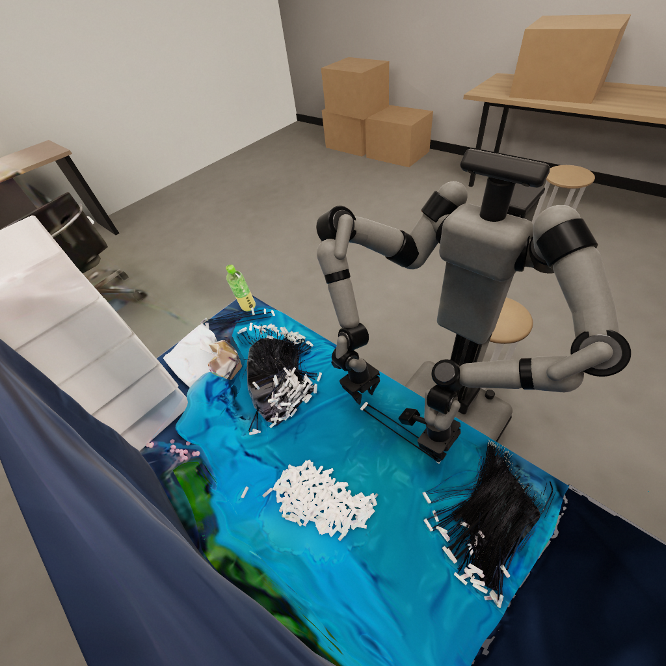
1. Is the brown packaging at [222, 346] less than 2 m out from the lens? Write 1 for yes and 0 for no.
1
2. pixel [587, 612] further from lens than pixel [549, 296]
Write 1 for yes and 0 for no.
0
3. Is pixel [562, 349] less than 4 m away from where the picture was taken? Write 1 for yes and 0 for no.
1
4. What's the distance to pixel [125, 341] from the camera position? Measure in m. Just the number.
0.873
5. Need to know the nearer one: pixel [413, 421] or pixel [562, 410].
pixel [413, 421]
